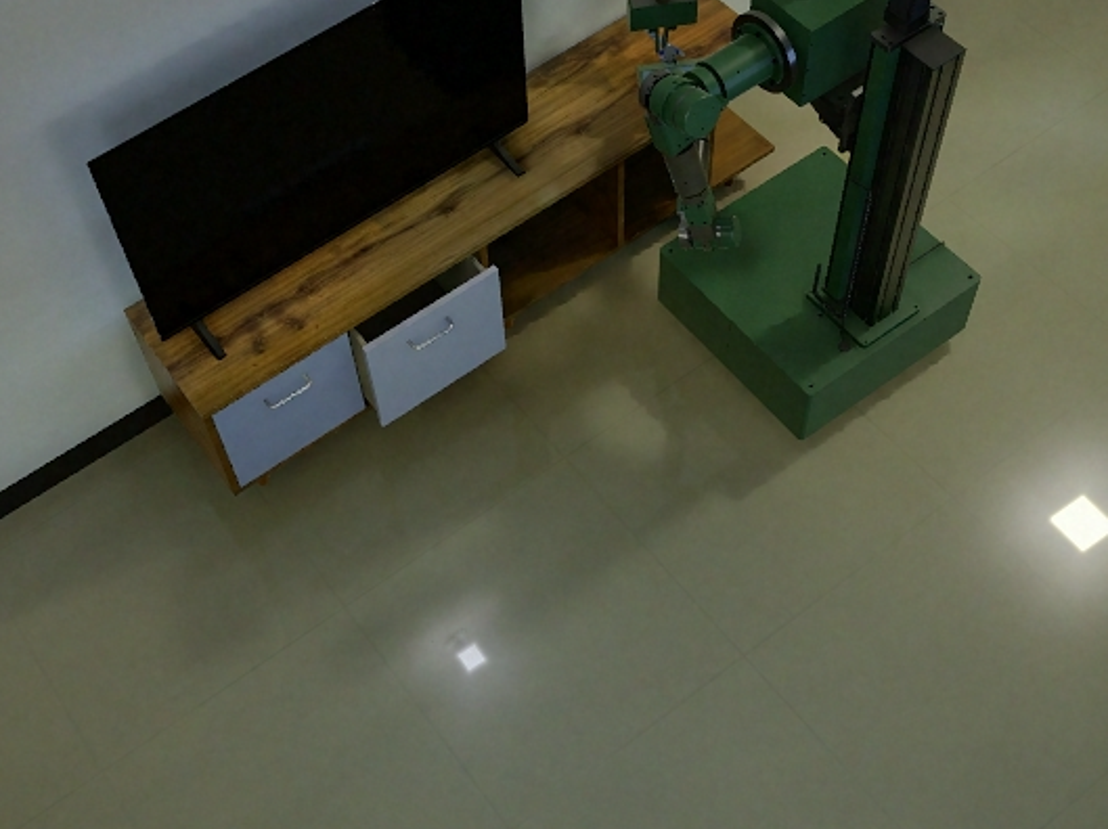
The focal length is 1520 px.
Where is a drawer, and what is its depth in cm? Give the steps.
Pixel: (269, 417)
Edges: (226, 451), (355, 370)
Size in pixels = √((355 - 226)² + (451 - 370)²) = 152 px
Physical size ≈ 33.4 cm
Distance = focal length × physical size / size in pixels = 1520 × 33.4 / 152 = 334.0 cm
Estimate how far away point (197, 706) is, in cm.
323.0
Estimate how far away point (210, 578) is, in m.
3.402
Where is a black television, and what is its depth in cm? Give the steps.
Pixel: (386, 95)
Edges: (132, 272), (523, 54)
Size in pixels = √((523 - 132)² + (272 - 54)²) = 448 px
Physical size ≈ 96.1 cm
Distance = focal length × physical size / size in pixels = 1520 × 96.1 / 448 = 326.1 cm
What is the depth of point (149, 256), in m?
2.986
